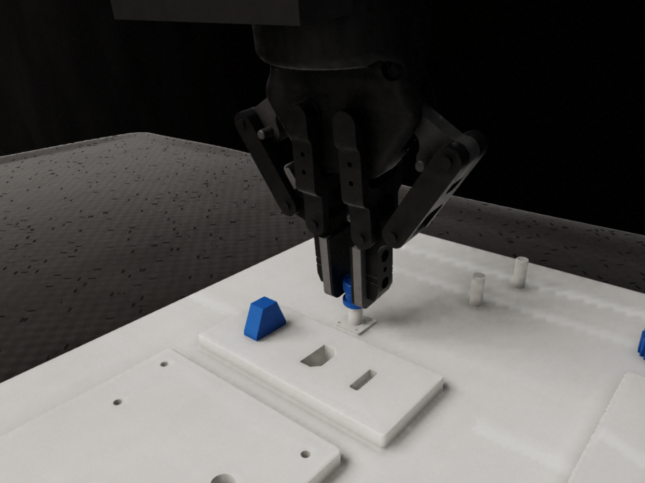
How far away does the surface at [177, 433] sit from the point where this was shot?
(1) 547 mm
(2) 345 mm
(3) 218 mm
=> 3
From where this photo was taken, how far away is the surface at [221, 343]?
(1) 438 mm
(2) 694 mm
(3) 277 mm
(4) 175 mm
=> 3
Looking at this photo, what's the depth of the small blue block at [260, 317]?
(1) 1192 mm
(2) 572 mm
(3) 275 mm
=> 3
